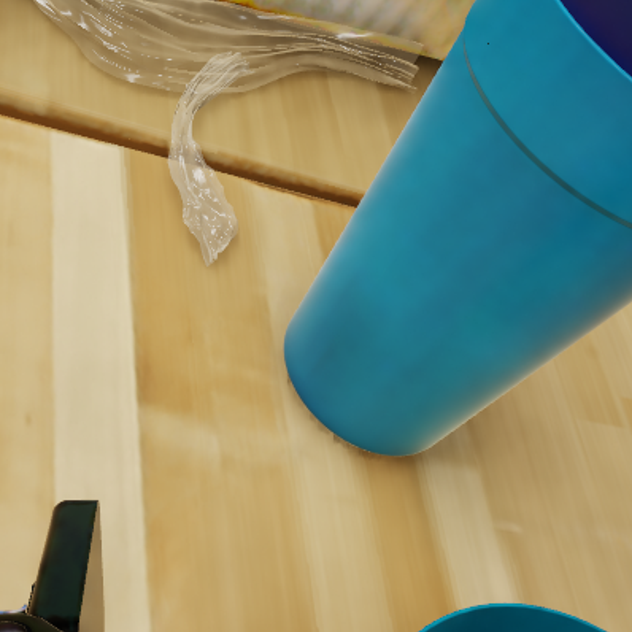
(1) Quick one: point (x=211, y=124) nearer the lens than point (x=467, y=250)?
Solution: no
(2) In terms of distance from the camera, by what margin does the cling film at pixel (x=237, y=53) exceed point (x=493, y=559), in metres?
Solution: ~0.095 m
(3) camera to point (x=38, y=270) distance pls
Give it in metres.
Solution: ~0.340 m
(4) nearer the camera? point (x=313, y=183) or point (x=132, y=324)
Solution: point (x=132, y=324)
(5) Tell me how far into the scene point (x=566, y=259) sits, measured from the camera. Give it in metres.
Solution: ~0.281 m
(6) Distance from the cling film at pixel (x=237, y=53) to point (x=313, y=183), in metres?
Solution: ~0.064 m
(7) What distance is there between point (x=566, y=259) and point (x=211, y=124), in metres?
Solution: ~0.191 m
